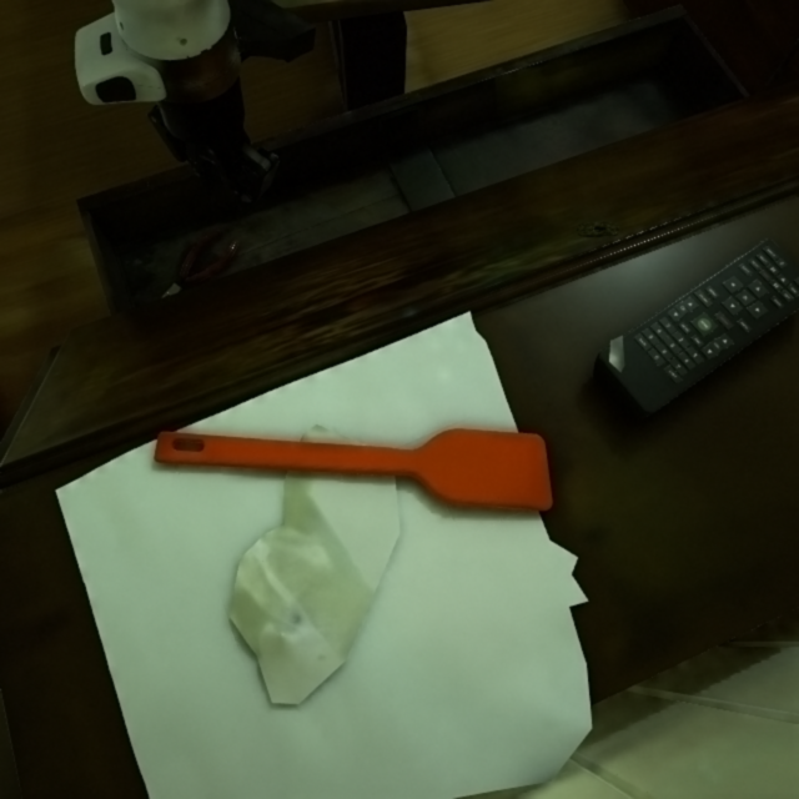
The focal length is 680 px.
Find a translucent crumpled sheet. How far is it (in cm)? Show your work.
Position in the image: (323, 544)
Opposite edges: (263, 678), (350, 473)
Apparent size = sqrt((350 - 263)^2 + (678 - 473)^2) = 223 px
Physical size: about 13.5 cm
Distance = focal length * physical size / apparent size = 680 * 13.5 / 223 = 41.2 cm
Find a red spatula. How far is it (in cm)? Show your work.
Position in the image: (509, 476)
Opposite edges: (156, 445), (549, 473)
Apparent size = sqrt((549 - 156)^2 + (473 - 445)^2) = 394 px
Physical size: about 26.0 cm
Distance = focal length * physical size / apparent size = 680 * 26.0 / 394 = 44.9 cm
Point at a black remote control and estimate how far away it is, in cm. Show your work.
Position in the image: (666, 343)
Opposite edges: (607, 394), (793, 261)
Apparent size = sqrt((793 - 607)^2 + (394 - 261)^2) = 229 px
Physical size: about 16.7 cm
Distance = focal length * physical size / apparent size = 680 * 16.7 / 229 = 49.6 cm
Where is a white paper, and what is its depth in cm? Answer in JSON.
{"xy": [448, 717], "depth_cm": 40.5}
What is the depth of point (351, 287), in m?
0.606
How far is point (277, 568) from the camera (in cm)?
42.7
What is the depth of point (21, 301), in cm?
168.2
